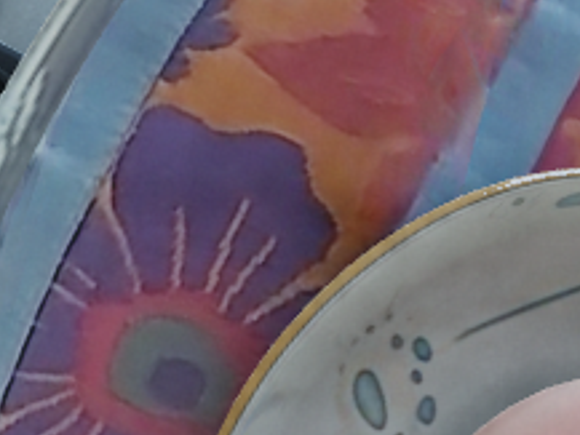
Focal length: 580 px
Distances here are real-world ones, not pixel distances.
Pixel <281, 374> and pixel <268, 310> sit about 2.8 centimeters from each other.
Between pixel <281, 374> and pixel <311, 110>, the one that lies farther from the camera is pixel <311, 110>.
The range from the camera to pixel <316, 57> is 13.9 centimeters.
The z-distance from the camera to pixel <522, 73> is 14.1 centimeters.
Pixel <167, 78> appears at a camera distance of 13.7 centimeters.
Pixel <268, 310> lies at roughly 13.5 centimeters from the camera.
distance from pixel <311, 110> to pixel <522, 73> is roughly 5.7 centimeters
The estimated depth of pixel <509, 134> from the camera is 13.7 centimeters.
